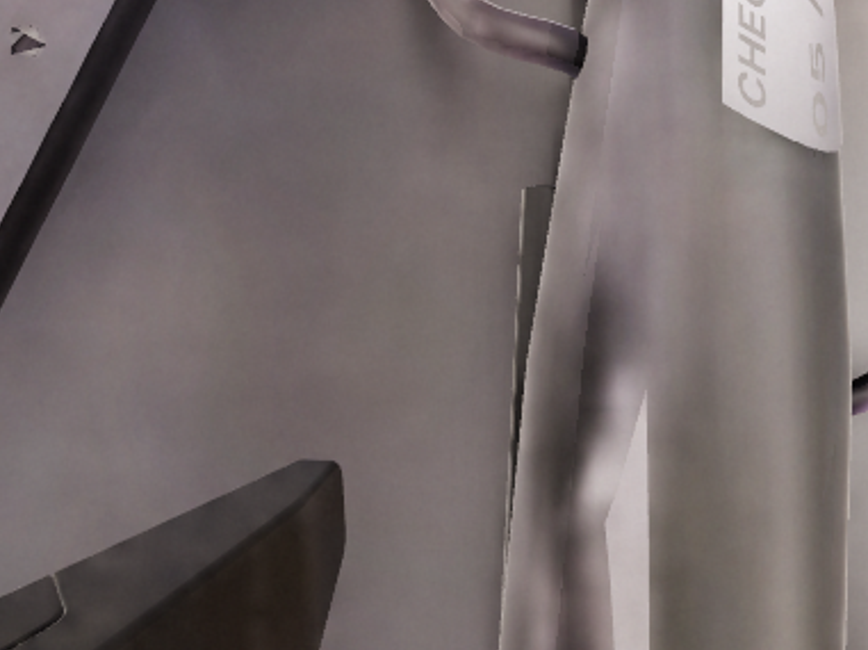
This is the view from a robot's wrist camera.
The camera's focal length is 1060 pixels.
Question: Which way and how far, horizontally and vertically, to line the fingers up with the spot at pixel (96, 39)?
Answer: Left: 9.1 centimeters, then up: 4.1 centimeters

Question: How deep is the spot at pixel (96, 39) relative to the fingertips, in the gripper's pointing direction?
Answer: ~8.0 centimeters

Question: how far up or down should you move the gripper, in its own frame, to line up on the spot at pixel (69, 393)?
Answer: Down: 1.5 centimeters

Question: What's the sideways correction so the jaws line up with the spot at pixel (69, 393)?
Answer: Left: 10.0 centimeters

